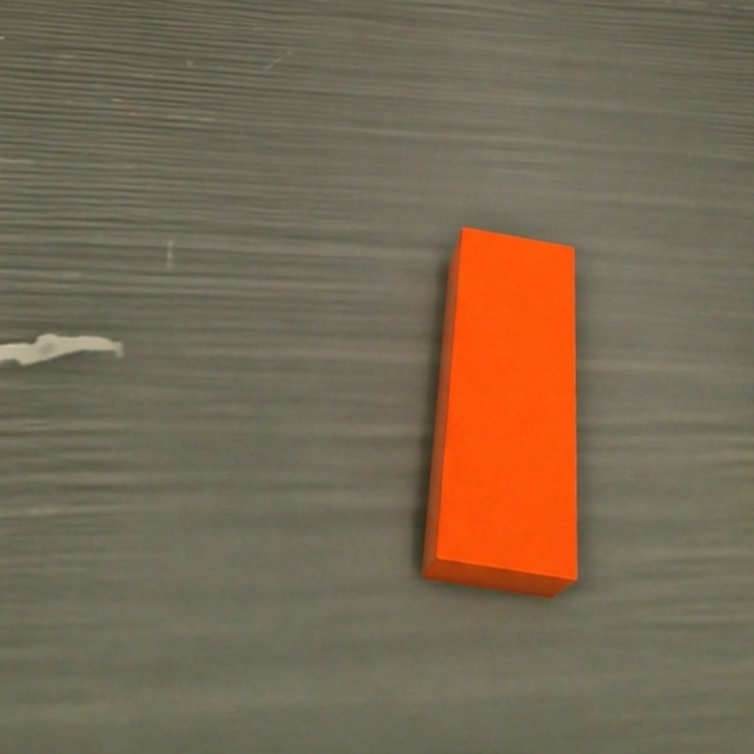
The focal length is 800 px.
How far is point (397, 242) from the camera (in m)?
0.192
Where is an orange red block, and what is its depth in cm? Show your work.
Position in the image: (486, 410)
Endpoints: (437, 406), (575, 418)
Size in the image = sqrt((575 - 437)^2 + (418 - 406)^2) = 139 px
True size: about 2.8 cm
Distance = focal length * true size / size in the image = 800 * 2.8 / 139 = 16.1 cm
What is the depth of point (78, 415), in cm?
16.0
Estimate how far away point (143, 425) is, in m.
0.160
